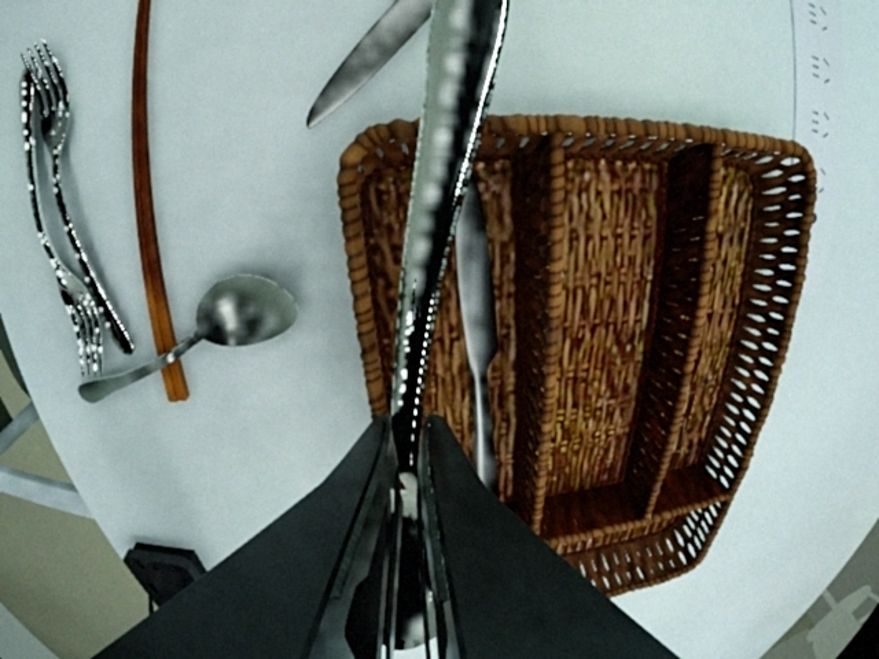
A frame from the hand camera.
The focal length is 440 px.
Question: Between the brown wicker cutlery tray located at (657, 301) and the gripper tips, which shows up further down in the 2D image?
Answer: In the 2D image, the gripper tips appear further down.

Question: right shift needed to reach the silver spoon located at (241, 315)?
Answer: no

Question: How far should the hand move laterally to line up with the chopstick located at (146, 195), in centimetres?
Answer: 13.8 centimetres left, roughly.

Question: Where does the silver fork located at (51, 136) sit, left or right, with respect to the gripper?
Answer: Easy: left.

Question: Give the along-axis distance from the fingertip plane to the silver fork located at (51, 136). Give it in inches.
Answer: Looks like 4.9 inches.

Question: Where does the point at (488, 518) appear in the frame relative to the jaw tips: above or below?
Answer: The point at (488, 518) appears below the jaw tips in the frame.

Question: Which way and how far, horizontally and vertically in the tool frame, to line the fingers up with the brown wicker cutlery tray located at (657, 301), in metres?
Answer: Go 0.139 metres right and 0.030 metres down.

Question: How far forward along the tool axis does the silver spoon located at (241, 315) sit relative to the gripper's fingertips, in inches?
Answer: About 4.9 inches, forward only.

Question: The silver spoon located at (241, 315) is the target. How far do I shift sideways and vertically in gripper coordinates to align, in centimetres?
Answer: It's 9.4 centimetres left and 3.1 centimetres down in the gripper's frame.

